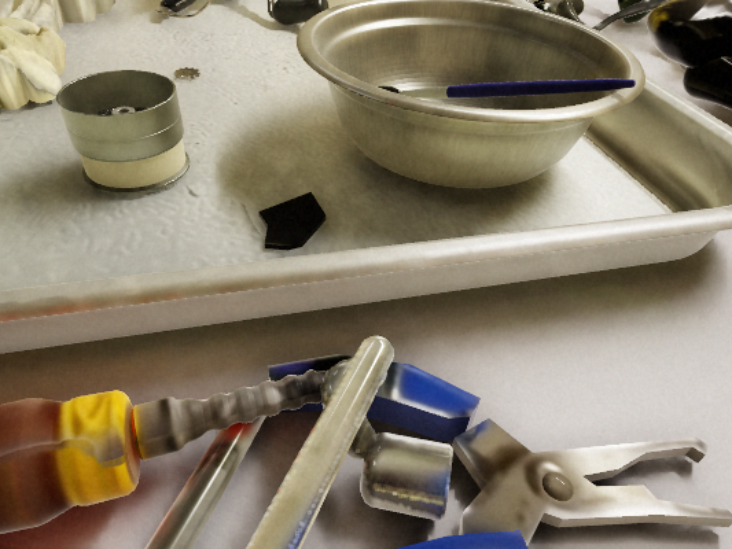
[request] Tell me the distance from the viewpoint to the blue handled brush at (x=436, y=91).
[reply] 226 millimetres
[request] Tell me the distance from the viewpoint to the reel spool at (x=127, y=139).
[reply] 182 millimetres
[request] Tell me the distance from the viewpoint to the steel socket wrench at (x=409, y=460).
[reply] 109 millimetres
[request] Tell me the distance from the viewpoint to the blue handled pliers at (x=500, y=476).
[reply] 118 millimetres
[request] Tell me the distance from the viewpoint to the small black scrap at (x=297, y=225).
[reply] 185 millimetres
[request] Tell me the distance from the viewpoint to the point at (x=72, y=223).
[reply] 183 millimetres
